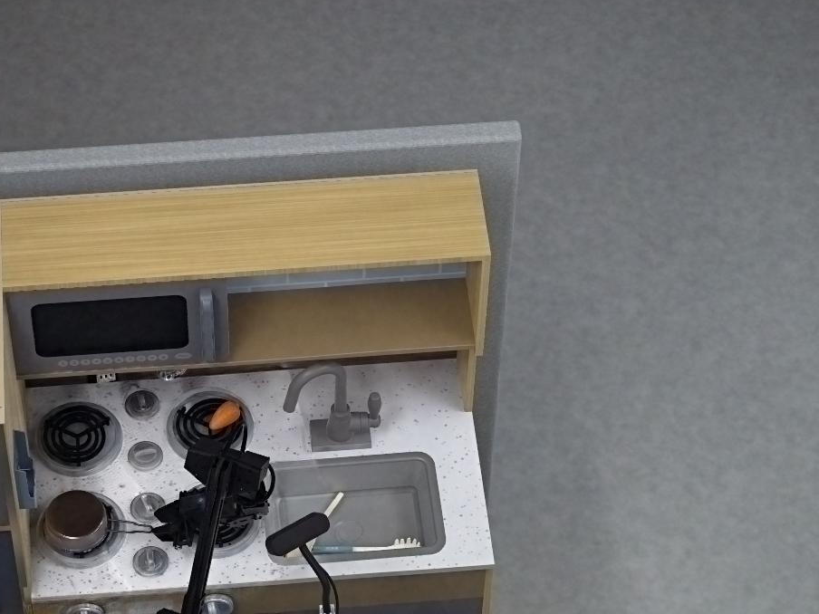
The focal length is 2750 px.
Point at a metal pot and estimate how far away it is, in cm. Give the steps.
Position in the image: (75, 518)
Opposite edges: (88, 491), (101, 541)
Size in pixels = sqrt((101 - 88)**2 + (541 - 491)**2) = 52 px
Physical size ~ 7.7 cm
Distance from the camera = focal length * physical size / size in pixels = 2750 * 7.7 / 52 = 407.2 cm
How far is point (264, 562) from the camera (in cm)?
408.1
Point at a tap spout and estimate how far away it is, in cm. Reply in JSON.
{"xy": [329, 367], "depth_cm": 406.2}
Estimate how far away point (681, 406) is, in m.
5.014
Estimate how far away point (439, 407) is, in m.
4.262
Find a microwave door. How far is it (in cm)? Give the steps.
Position in the image: (166, 313)
Opposite edges: (10, 333), (228, 319)
Size in pixels = sqrt((228 - 10)**2 + (333 - 319)**2) = 218 px
Physical size ~ 31.1 cm
Distance from the camera = focal length * physical size / size in pixels = 2750 * 31.1 / 218 = 392.3 cm
